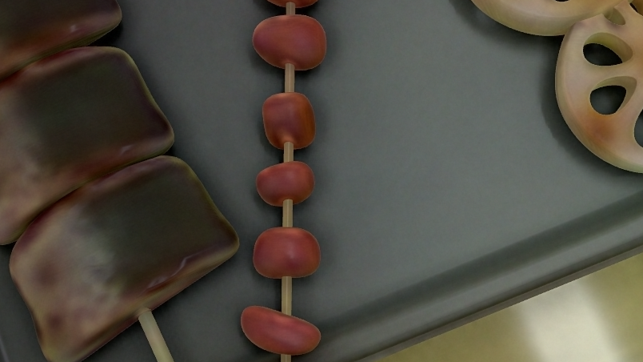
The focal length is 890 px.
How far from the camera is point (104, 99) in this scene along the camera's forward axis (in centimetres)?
22.6

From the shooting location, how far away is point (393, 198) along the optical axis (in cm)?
23.3

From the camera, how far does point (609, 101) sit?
0.234 metres

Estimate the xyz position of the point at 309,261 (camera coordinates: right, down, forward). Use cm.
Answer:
(-0.3, 1.9, 21.3)

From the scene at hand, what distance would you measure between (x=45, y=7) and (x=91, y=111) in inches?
1.23

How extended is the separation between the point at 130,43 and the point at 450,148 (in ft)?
0.300

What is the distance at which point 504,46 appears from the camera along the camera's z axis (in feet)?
0.781

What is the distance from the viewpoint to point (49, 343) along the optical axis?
0.217m

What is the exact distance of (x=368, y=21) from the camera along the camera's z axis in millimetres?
242

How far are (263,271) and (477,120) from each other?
70 mm

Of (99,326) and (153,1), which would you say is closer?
(99,326)

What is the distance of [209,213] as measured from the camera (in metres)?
0.220

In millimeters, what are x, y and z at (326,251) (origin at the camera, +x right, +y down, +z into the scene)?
(1, 18, 232)

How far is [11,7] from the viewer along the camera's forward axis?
23.1cm

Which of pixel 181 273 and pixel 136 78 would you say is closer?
pixel 181 273

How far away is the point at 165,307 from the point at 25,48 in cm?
7.5
